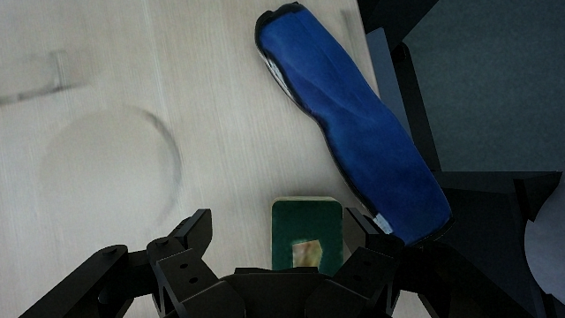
Operator: How far past the fingertips, in the pointing direction, is point (110, 83)?
Robot: 0.123 meters
Operator: I'm teleoperating. How do I nudge the gripper in its own frame to get to point (492, 261)?
Robot: 0.275 meters right / 0.114 meters down / 0.112 meters forward
Operator: Could you tell me how far to the left or right point (110, 83) is from the fingers?
Robot: 0.190 meters left
